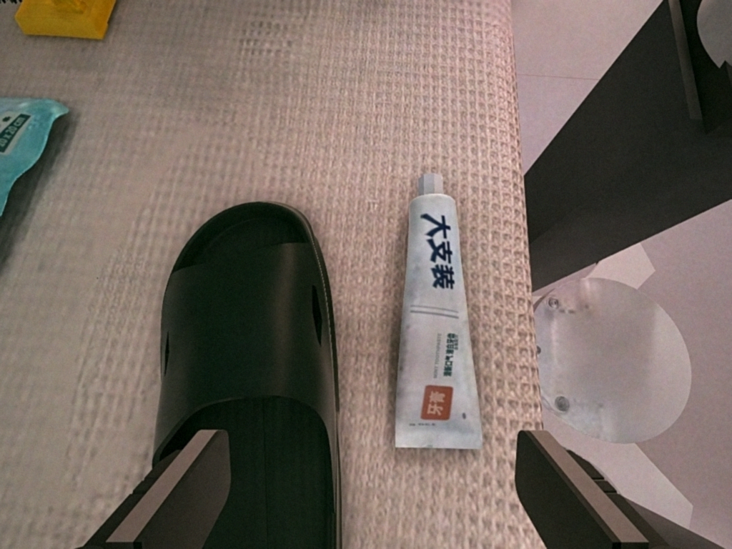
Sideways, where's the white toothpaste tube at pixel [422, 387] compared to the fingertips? Right by 3 centimeters.
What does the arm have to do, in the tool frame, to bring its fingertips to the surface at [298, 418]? Left by 4 centimeters, down by 5 centimeters, forward by 9 centimeters.
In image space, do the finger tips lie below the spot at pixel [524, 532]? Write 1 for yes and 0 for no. 0.
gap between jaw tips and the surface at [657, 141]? About 37 centimeters.
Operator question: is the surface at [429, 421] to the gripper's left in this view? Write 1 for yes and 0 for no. 0
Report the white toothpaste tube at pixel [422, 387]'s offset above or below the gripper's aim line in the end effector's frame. Down by 3 centimeters.
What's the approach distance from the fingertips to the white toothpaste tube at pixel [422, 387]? About 10 centimeters.
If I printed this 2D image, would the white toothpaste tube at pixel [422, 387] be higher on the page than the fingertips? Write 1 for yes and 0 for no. 1.
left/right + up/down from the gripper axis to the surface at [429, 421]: Right by 4 centimeters, down by 5 centimeters.
